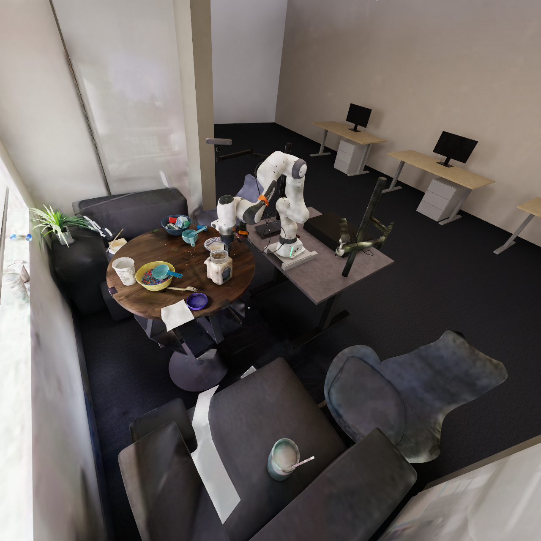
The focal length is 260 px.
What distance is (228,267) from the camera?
4.270 feet

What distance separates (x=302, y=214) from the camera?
1624 mm

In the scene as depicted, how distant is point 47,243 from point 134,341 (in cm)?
110.8

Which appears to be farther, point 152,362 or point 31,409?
point 152,362

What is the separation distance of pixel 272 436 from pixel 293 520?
53.7 centimetres

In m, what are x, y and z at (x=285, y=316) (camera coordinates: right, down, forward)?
(0.154, 0.461, 2.607)

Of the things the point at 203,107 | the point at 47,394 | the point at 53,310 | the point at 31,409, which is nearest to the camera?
the point at 31,409

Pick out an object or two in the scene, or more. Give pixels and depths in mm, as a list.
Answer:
- potted plant [55, 222]: 2081 mm
- chair [410, 408]: 1590 mm
- cup [122, 270]: 1184 mm
- white paper [173, 311]: 1167 mm

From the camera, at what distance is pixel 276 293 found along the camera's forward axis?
9.283 ft

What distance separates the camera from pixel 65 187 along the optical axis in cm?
233.3

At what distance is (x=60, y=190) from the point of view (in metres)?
2.33

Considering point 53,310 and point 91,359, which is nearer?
point 53,310

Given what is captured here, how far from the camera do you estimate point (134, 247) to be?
1.48 meters

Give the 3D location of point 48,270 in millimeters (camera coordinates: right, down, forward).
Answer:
(-1651, -2, 1945)

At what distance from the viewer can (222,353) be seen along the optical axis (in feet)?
7.27

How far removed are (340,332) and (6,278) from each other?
239.6cm

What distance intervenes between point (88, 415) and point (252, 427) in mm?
1060

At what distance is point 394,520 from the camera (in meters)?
1.51
